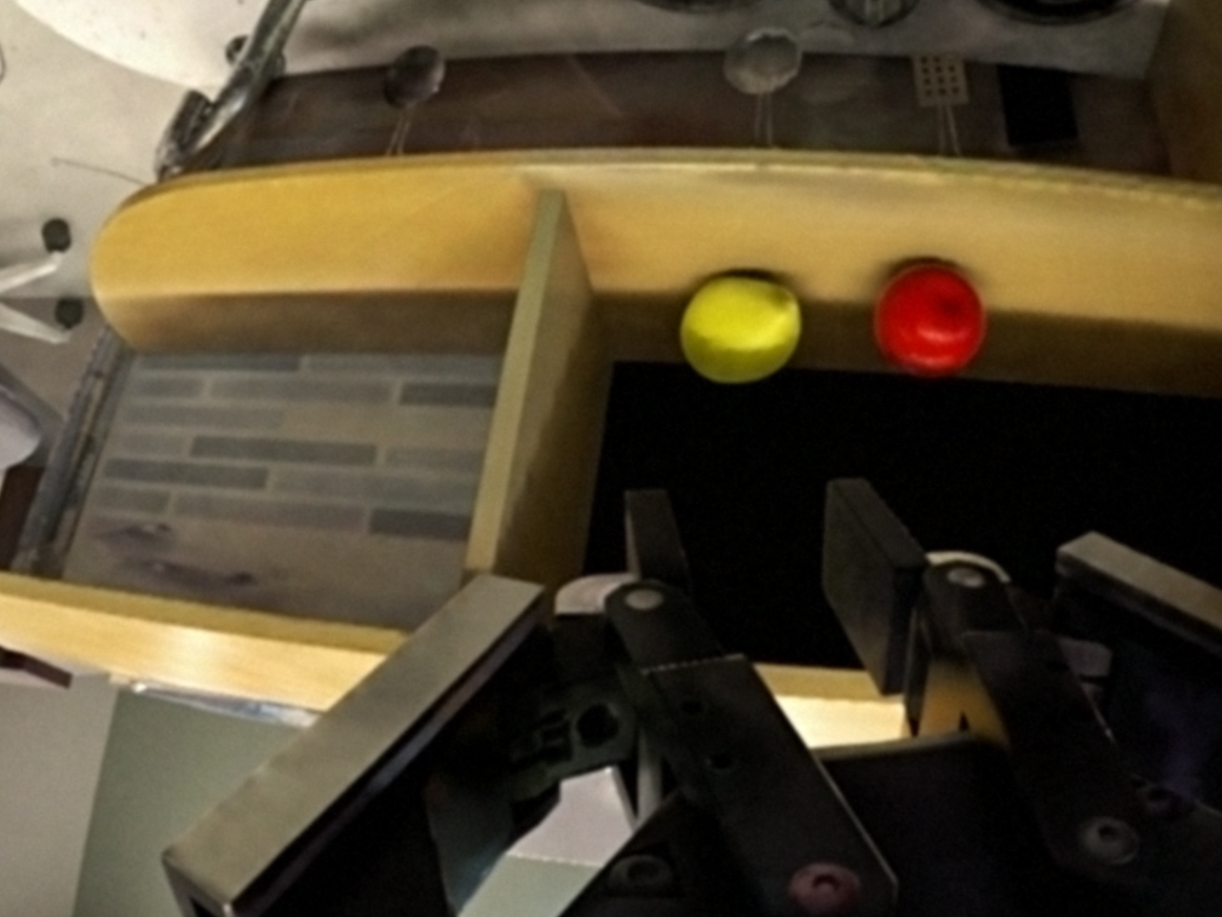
Width-wise, the yellow lemon comes in at 4.7 cm.
The real-world distance between the yellow lemon at pixel column 726, row 313 and the faucet at pixel column 209, row 129 is approximately 25.9 cm.
